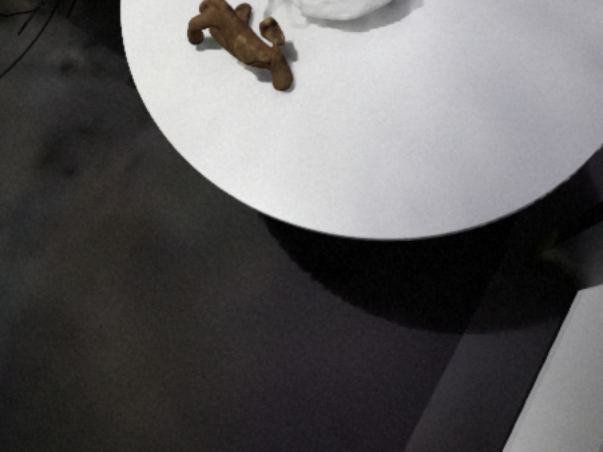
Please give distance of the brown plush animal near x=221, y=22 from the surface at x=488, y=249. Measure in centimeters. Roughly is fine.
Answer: 105
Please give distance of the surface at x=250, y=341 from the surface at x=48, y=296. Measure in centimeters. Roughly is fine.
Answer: 60
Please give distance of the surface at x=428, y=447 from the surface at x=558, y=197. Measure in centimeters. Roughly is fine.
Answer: 81
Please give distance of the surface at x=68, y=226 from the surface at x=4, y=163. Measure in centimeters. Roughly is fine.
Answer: 30
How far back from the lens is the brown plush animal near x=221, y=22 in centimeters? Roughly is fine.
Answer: 96
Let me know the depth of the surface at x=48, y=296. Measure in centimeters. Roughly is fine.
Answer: 175
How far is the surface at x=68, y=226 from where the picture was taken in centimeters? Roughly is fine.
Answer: 179
